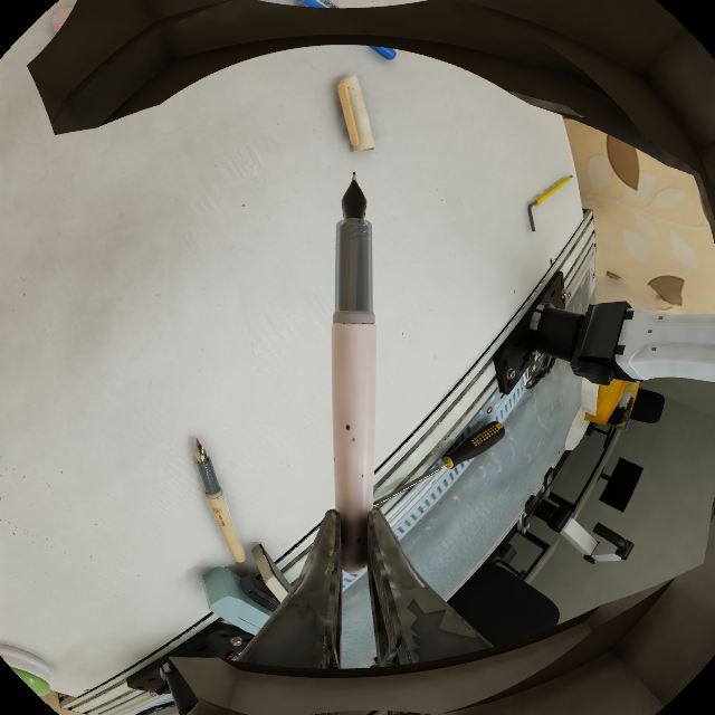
Query: what is distance between pixel [697, 351] and the pale pink pen at [345, 421]
Use inches. Answer in JSON.
Result: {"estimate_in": 11.3}
Query: what is distance between the cream pen cap at [352, 110] and the beige pen at [231, 542]
Use inches. Answer in JSON.
Result: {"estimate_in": 12.1}
Query: what is distance between pixel [272, 581] and pixel [123, 229]
Use inches. Answer in JSON.
Result: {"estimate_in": 9.9}
Query: what is distance between pixel [245, 108] and pixel [447, 102]
Use inches. Answer in JSON.
Result: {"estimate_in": 7.0}
Query: what is distance between pixel [575, 326] and pixel [464, 378]
Use inches. Answer in JSON.
Result: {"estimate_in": 6.2}
Query: Tell me which of the beige pen at [231, 542] and pixel [575, 326] sits nearer to the lens. Answer in JSON.
Result: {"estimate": "beige pen at [231, 542]"}
